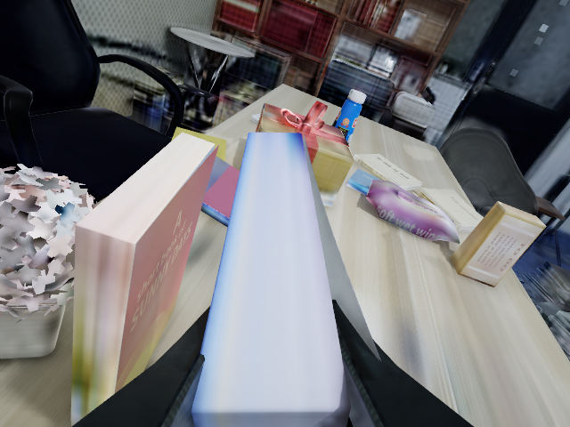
Q: Please tell me the depth of the book at [113, 277] as seen from the camera.
A: Around 7.1 inches.
Q: Need the tan rectangular block at [492, 237]'s length.
A: Approximately 6.5 inches.
Q: I need to know which is nearer the camera, the grey book at [285, 254] or the purple packet at [379, 191].
A: It's the grey book.
Q: Could you work out the distance between the book at [113, 277] and the grey book at [285, 254]?
A: ~5.0 inches
Q: Please, the length of the purple packet at [379, 191]?
A: Probably 8.8 inches.
